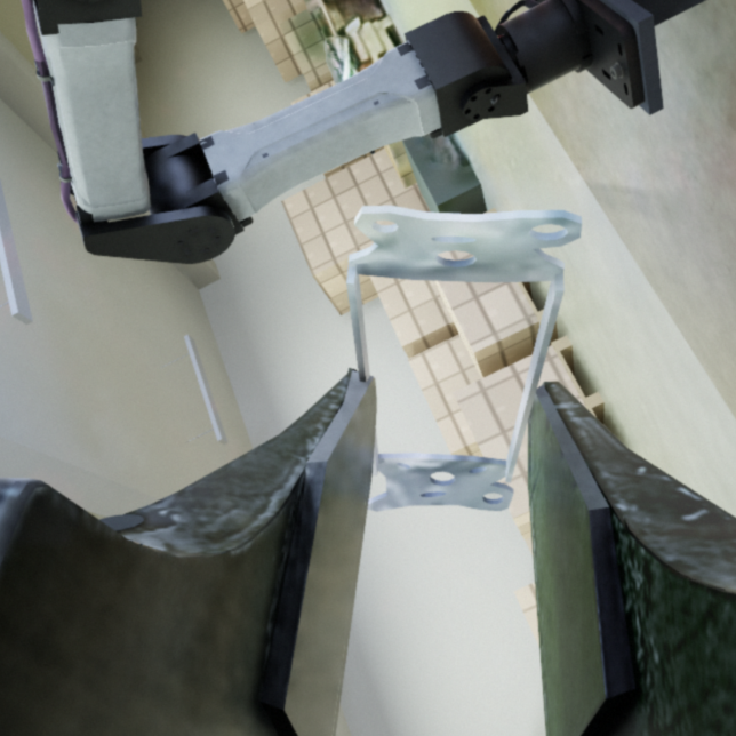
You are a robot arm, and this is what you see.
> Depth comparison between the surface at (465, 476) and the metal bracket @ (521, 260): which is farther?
the surface at (465, 476)
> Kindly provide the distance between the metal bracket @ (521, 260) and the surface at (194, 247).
59.6 cm
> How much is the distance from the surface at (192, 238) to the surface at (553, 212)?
59.6 cm
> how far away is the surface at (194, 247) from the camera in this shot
67.1 cm
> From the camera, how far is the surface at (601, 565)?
8.1 cm
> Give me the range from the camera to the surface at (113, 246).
63.0 cm
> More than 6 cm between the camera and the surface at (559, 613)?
yes
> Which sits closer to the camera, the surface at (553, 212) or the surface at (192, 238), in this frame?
the surface at (553, 212)
